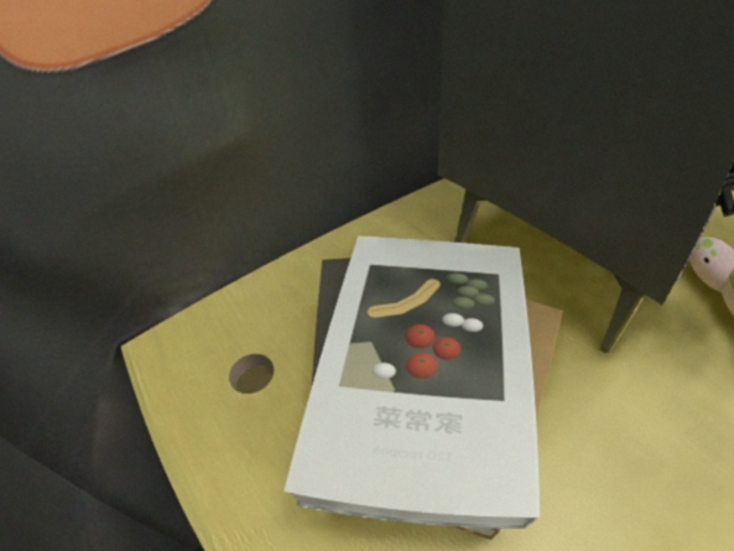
<question>Depth to pixel [442, 447], please. Answer in cm. A rough figure will do. Leave out the unit.</question>
<answer>26</answer>
<question>How far back from the lens is the white book near [444, 364] in cm? A rough figure will do. Leave out the unit.</question>
<answer>31</answer>
<question>Can you tell if pixel [485, 37] is closer to the camera than pixel [691, 209]? Yes or no?</question>
<answer>no</answer>
<question>Tell me the distance between the white book near [444, 364] and pixel [691, 209]. Answer in cm. A rough figure will do. Leave out the unit.</question>
<answer>25</answer>
<question>Which of the two, pixel [454, 245] or pixel [681, 212], is further from the camera?</question>
<answer>pixel [454, 245]</answer>
<question>What's the range from the camera to pixel [453, 383] in cm? A rough figure will do. Leave out the unit.</question>
<answer>30</answer>
<question>Distance of pixel [628, 273] from the lens in cm? A rough figure will do. Leave out the unit.</question>
<answer>35</answer>
